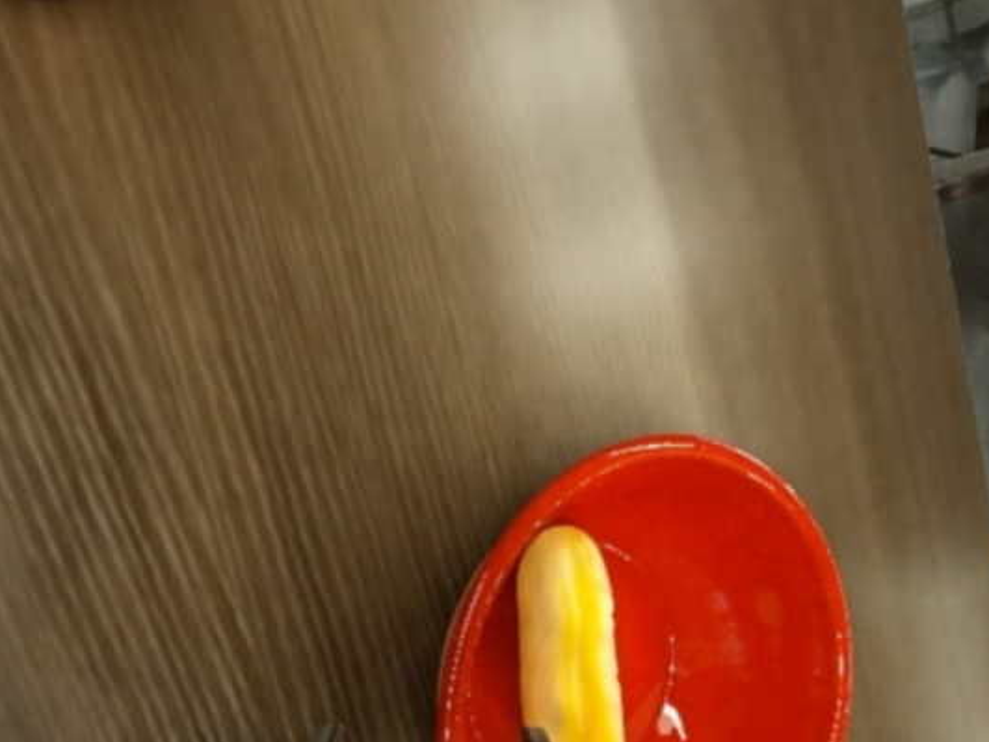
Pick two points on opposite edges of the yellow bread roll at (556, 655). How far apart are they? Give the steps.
True size ≈ 3.0 cm
Opposite edges: (520, 658), (615, 652)
Size in the image = √((615 − 520)² + (658 − 652)²) = 95 px
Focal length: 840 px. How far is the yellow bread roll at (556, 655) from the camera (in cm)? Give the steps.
Distance from the camera = focal length × true size ÷ size in the image = 840 × 3.0 ÷ 95 = 26.5 cm
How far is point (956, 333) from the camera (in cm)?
39.9
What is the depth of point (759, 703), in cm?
30.3
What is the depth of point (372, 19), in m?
0.257
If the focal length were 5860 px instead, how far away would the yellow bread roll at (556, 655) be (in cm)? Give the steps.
Distance from the camera = focal length × true size ÷ size in the image = 5860 × 3.0 ÷ 95 = 185.1 cm
